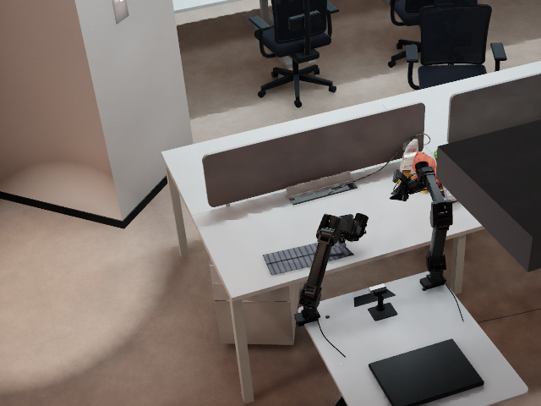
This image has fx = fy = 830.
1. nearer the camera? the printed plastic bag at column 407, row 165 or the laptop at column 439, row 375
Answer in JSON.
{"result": "laptop"}
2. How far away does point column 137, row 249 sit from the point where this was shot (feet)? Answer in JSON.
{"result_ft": 17.6}
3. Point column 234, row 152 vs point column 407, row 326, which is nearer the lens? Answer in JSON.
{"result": "point column 407, row 326"}
